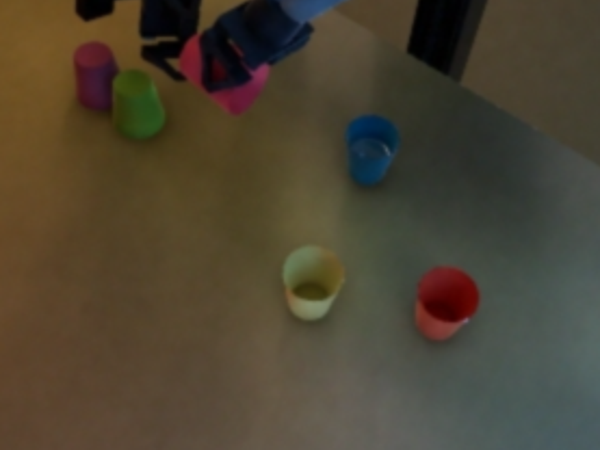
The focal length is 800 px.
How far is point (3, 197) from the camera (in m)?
1.09
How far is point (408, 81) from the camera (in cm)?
126.9
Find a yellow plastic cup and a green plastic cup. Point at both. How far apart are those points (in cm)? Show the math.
Yellow plastic cup: pixel (325, 275), depth ≈ 103.1 cm
Green plastic cup: pixel (131, 104), depth ≈ 111.3 cm
Gap in the image plane ≈ 35.6 cm
Depth gap = 111.3 - 103.1 = 8.2 cm
Total distance = √(gap in the image plane² + depth gap²) = √(35.6² + 8.2²) = 36.5 cm
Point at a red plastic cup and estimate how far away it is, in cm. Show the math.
Pixel: (440, 306)
Opposite edges: (418, 324), (467, 275)
Apparent size = √((467 - 418)² + (324 - 275)²) = 69 px
Actual size ≈ 8.8 cm
Distance from the camera = focal length × actual size / apparent size = 800 × 8.8 / 69 = 102.0 cm
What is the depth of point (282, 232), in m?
1.10
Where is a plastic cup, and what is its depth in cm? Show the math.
Pixel: (89, 72)
Opposite edges: (97, 41), (97, 110)
Apparent size = 110 - 41 = 69 px
Actual size ≈ 10.1 cm
Distance from the camera = focal length × actual size / apparent size = 800 × 10.1 / 69 = 117.1 cm
